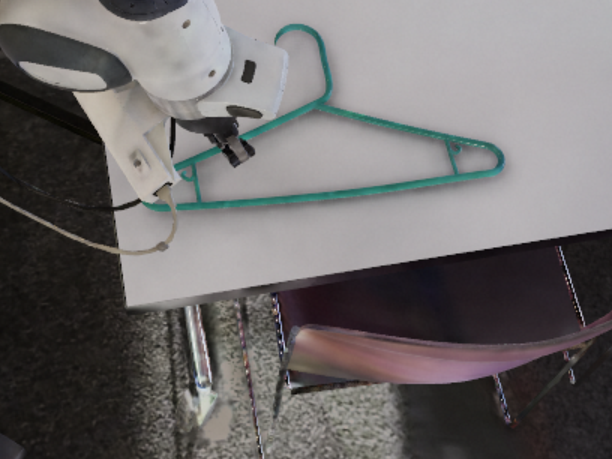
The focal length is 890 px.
(1) So is the green coat hanger at pixel <323, 98> further from the camera than 52 cm, would you say?
(A) No (B) Yes
Solution: B
(2) Report the depth value at the maroon-pink chair at pixel <321, 333>.
(A) 30.6 cm (B) 95.4 cm (C) 54.0 cm
Solution: B
(3) Less than 49 cm from the camera: is that where pixel <323, 30> is?
(A) Yes (B) No
Solution: B
(4) How far does pixel <126, 3> lie from the point of view of this shot?
(A) 64.8 cm (B) 30.3 cm
Solution: A
(5) More than 200 cm between the camera and pixel <485, 201>?
(A) Yes (B) No
Solution: B
(6) For this image, determine the depth of pixel <390, 195>.
(A) 100.2 cm (B) 154.7 cm (C) 64.9 cm
Solution: A
(7) Tell me how far it is between pixel <203, 228> and pixel <368, 93>.
(A) 13.4 cm (B) 52.9 cm (C) 26.6 cm
Solution: C
